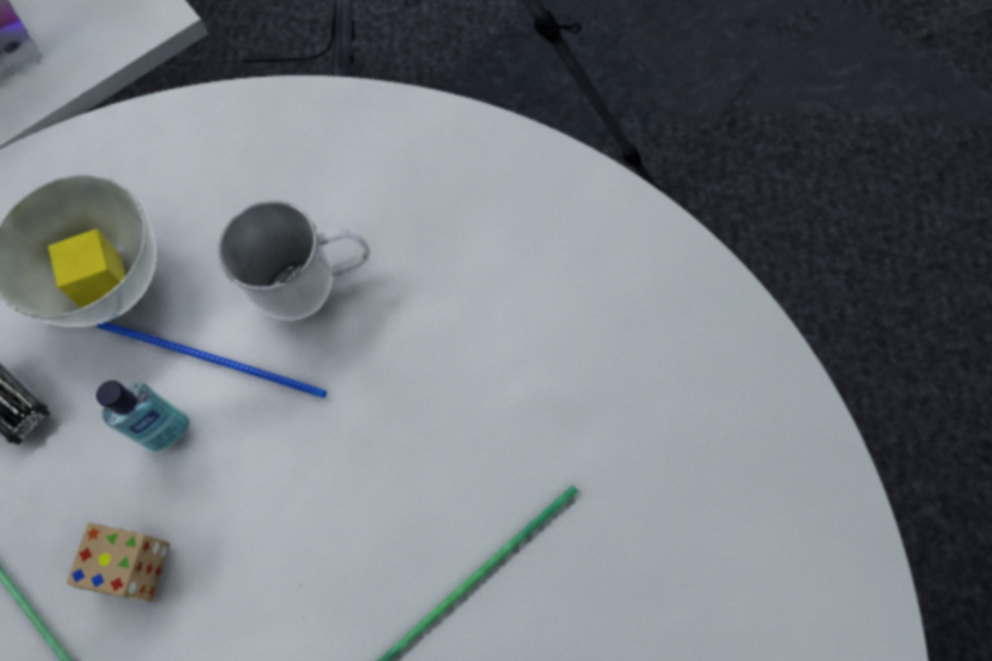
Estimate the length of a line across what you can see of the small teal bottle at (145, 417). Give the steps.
Actual size: about 4.8 cm
Opposite edges: (130, 439), (161, 396)
Size in pixels = sqrt((161 - 130)^2 + (439 - 396)^2) = 53 px
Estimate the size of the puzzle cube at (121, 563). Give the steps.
Actual size: about 7.4 cm
Opposite edges: (76, 551), (161, 574)
Size in pixels = sqrt((161 - 76)^2 + (574 - 551)^2) = 88 px
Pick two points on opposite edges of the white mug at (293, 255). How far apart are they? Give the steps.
Actual size: about 10.7 cm
Opposite edges: (246, 207), (329, 292)
Size in pixels = sqrt((329 - 246)^2 + (292 - 207)^2) = 119 px
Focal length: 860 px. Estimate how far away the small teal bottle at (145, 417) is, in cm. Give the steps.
Distance = focal length * actual size / size in pixels = 860 * 4.8 / 53 = 77.9 cm
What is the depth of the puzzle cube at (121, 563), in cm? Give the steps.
Distance = focal length * actual size / size in pixels = 860 * 7.4 / 88 = 72.3 cm
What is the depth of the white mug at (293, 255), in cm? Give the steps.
Distance = focal length * actual size / size in pixels = 860 * 10.7 / 119 = 77.3 cm
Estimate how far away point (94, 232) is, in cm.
82.9
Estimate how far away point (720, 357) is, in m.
0.801
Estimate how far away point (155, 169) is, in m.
0.918
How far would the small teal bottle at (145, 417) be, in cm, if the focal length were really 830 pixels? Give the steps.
Distance = focal length * actual size / size in pixels = 830 * 4.8 / 53 = 75.2 cm
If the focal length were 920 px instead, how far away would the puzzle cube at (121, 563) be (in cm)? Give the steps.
Distance = focal length * actual size / size in pixels = 920 * 7.4 / 88 = 77.4 cm
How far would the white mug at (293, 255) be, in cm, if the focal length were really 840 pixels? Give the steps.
Distance = focal length * actual size / size in pixels = 840 * 10.7 / 119 = 75.5 cm
